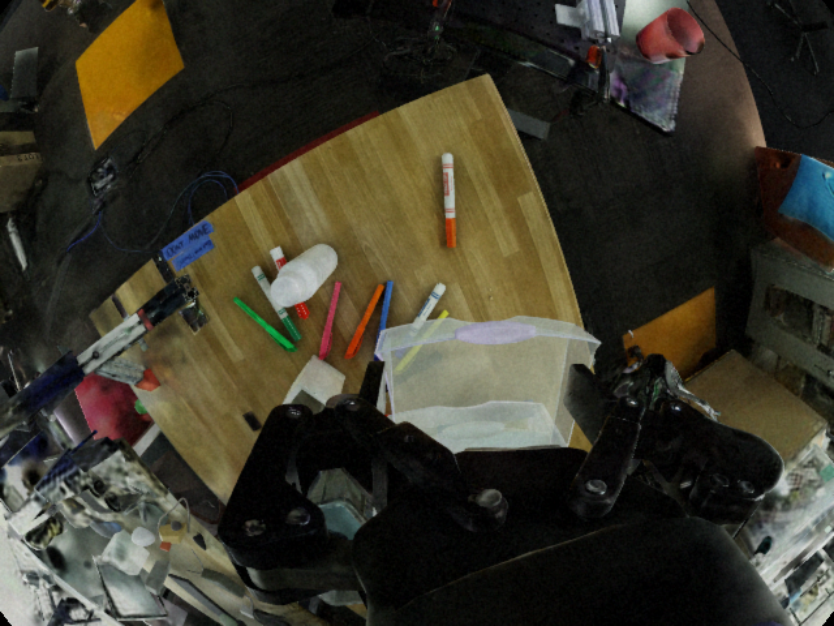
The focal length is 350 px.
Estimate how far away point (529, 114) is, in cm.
111.2
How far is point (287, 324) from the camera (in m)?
0.537
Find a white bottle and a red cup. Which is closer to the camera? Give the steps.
White bottle: pixel (319, 264), depth ≈ 42.2 cm
Red cup: pixel (673, 43), depth ≈ 31.3 cm
Comparison: 31.3 < 42.2
Closer: red cup
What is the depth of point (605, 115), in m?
1.105
